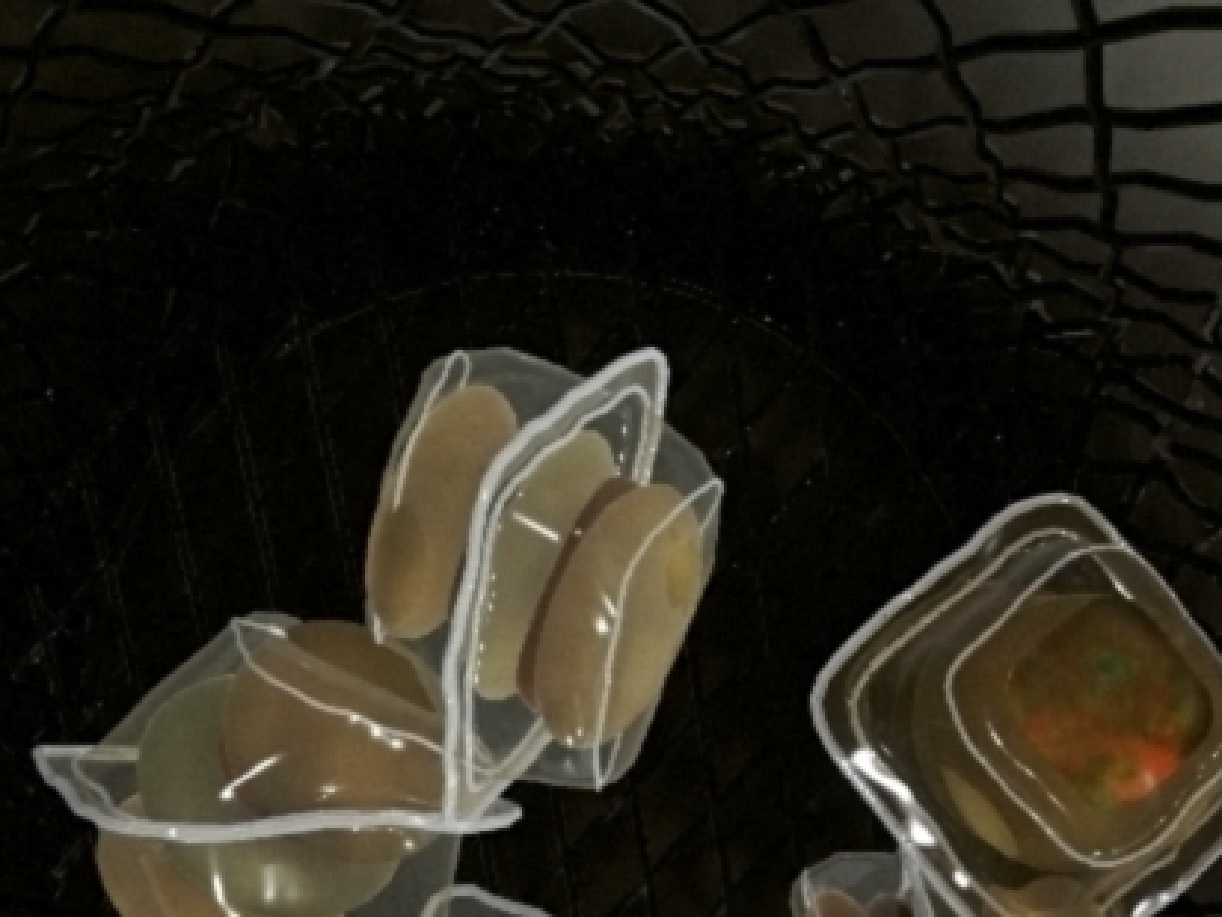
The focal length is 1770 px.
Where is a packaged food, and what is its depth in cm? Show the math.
Position in the image: (1066, 651)
Opposite edges: (922, 577), (1179, 895)
Apparent size = √((1179 - 922)² + (895 - 577)²) = 409 px
True size ≈ 4.0 cm
Distance = focal length · true size / apparent size = 1770 · 4.0 / 409 = 17.3 cm
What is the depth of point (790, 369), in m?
0.18
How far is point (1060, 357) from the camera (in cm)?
18.3
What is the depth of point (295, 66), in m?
0.13
